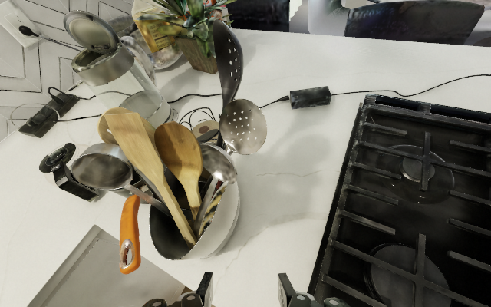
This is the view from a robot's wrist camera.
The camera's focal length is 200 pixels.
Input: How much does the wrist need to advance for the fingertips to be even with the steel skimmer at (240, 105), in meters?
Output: 0.098
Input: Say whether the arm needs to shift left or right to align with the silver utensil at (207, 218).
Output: left
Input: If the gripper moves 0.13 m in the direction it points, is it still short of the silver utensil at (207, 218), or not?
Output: no
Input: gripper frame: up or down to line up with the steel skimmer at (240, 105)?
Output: up
